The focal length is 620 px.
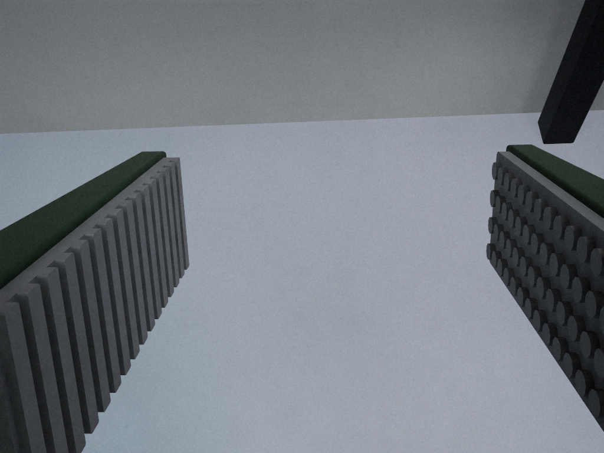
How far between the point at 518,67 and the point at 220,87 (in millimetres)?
473

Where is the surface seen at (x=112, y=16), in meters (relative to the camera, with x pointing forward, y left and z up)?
(0.887, 0.272, 0.301)

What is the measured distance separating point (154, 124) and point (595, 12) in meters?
0.70

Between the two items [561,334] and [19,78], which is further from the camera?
[19,78]

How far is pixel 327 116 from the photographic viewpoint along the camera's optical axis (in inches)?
41.98

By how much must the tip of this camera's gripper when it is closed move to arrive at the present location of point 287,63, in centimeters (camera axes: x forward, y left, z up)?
(84.2, 2.9, 25.0)

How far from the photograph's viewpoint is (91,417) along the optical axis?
0.235 ft

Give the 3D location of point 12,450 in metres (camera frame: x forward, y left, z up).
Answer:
(0.057, 0.026, -0.020)

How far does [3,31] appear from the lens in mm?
911

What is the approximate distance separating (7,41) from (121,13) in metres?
0.19

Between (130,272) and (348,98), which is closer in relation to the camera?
(130,272)

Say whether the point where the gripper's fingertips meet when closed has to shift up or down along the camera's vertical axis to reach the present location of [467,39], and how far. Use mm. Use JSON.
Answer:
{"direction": "up", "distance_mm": 274}

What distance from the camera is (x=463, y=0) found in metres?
0.86

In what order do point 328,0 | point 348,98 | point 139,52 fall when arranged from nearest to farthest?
point 328,0 → point 139,52 → point 348,98

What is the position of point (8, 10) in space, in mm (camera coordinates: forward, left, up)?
(880, 417, 306)

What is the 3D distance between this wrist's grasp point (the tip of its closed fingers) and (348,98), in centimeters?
93.5

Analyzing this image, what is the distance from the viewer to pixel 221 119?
1.07 m

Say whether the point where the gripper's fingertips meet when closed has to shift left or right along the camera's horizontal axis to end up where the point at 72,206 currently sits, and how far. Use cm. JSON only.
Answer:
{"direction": "left", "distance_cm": 3.6}

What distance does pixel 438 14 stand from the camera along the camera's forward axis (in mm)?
883

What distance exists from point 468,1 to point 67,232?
0.89 meters

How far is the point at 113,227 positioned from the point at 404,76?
95.5 centimetres

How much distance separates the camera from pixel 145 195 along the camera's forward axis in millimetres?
94

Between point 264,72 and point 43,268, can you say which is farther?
point 264,72

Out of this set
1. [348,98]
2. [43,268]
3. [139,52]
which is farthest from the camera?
[348,98]

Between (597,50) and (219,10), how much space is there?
527 mm

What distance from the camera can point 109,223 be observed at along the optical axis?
78 mm

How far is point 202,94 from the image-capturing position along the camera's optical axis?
1021 millimetres
